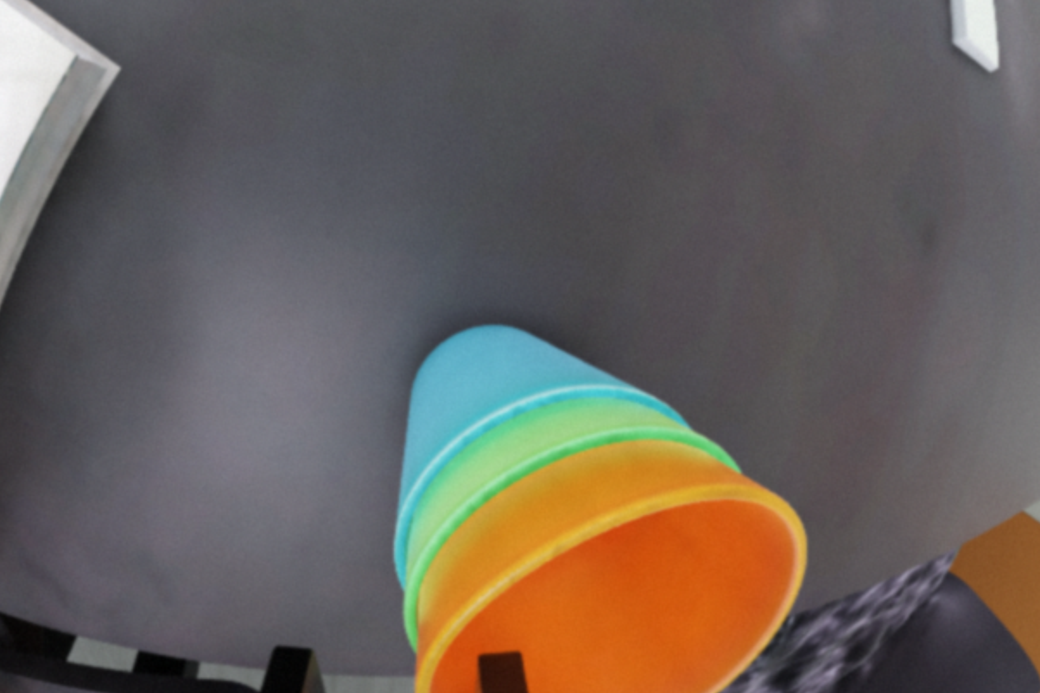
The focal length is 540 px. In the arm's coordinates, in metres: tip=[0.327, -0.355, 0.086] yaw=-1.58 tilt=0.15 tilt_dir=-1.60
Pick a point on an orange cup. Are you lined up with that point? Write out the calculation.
Orange cup: pixel (634, 562)
Spot straight below the gripper: (371, 404)
Gap right in the picture ≈ 0.067 m
Gap up in the picture ≈ -0.016 m
Picture right, in the arm's axes = (cos(yaw), sin(yaw)) = (cos(-1.58), sin(-1.58)) = (-0.009, -1.000)
Picture up, in the arm's axes = (-sin(yaw), cos(yaw)) = (1.000, -0.009)
Move = gap right * picture right + gap up * picture up = 0.067 * (-0.009, -1.000) + (-0.016) * (1.000, -0.009) = (-0.017, -0.067) m
Target = tip + move = (0.327, -0.355) + (-0.017, -0.067) = (0.310, -0.422) m
Distance to move = sqrt((-0.017)^2 + (-0.067)^2) = 0.069 m
Lined up (within 0.02 m)? 0.069 >= 0.02, so no
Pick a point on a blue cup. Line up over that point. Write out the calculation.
Blue cup: pixel (444, 419)
Spot straight below the gripper: (371, 404)
Gap right in the picture ≈ 0.016 m
Gap up in the picture ≈ 0.028 m (measured in the arm's xy plane; from this camera angle, the point appears below the landing spot)
Picture right, in the arm's axes = (cos(yaw), sin(yaw)) = (cos(-1.58), sin(-1.58)) = (-0.009, -1.000)
Picture up, in the arm's axes = (-sin(yaw), cos(yaw)) = (1.000, -0.009)
Move = gap right * picture right + gap up * picture up = 0.016 * (-0.009, -1.000) + 0.028 * (1.000, -0.009) = (0.028, -0.016) m
Target = tip + move = (0.327, -0.355) + (0.028, -0.016) = (0.355, -0.371) m
Distance to move = sqrt(0.028^2 + (-0.016)^2) = 0.032 m
Lined up before the move (within 0.02 m)? 0.032 >= 0.02, so no
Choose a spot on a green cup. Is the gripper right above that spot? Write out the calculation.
Green cup: pixel (517, 434)
Spot straight below the gripper: (371, 404)
Gap right in the picture ≈ 0.027 m
Gap up in the picture ≈ 0.036 m (measured in the arm's xy plane; from this camera angle, the point appears below the landing spot)
Picture right, in the arm's axes = (cos(yaw), sin(yaw)) = (cos(-1.58), sin(-1.58)) = (-0.009, -1.000)
Picture up, in the arm's axes = (-sin(yaw), cos(yaw)) = (1.000, -0.009)
Move = gap right * picture right + gap up * picture up = 0.027 * (-0.009, -1.000) + 0.036 * (1.000, -0.009) = (0.036, -0.027) m
Target = tip + move = (0.327, -0.355) + (0.036, -0.027) = (0.363, -0.382) m
Distance to move = sqrt(0.036^2 + (-0.027)^2) = 0.045 m
Lined up (within 0.02 m)? 0.045 >= 0.02, so no
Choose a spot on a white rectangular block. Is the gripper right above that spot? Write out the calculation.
White rectangular block: pixel (983, 37)
Spot straight below the gripper: (371, 404)
Gap right in the picture ≈ 0.359 m
Gap up in the picture ≈ 0.196 m
Picture right, in the arm's axes = (cos(yaw), sin(yaw)) = (cos(-1.58), sin(-1.58)) = (-0.009, -1.000)
Picture up, in the arm's axes = (-sin(yaw), cos(yaw)) = (1.000, -0.009)
Move = gap right * picture right + gap up * picture up = 0.359 * (-0.009, -1.000) + 0.196 * (1.000, -0.009) = (0.193, -0.361) m
Target = tip + move = (0.327, -0.355) + (0.193, -0.361) = (0.520, -0.716) m
Distance to move = sqrt(0.193^2 + (-0.361)^2) = 0.409 m
Lined up (within 0.02 m)? 0.409 >= 0.02, so no
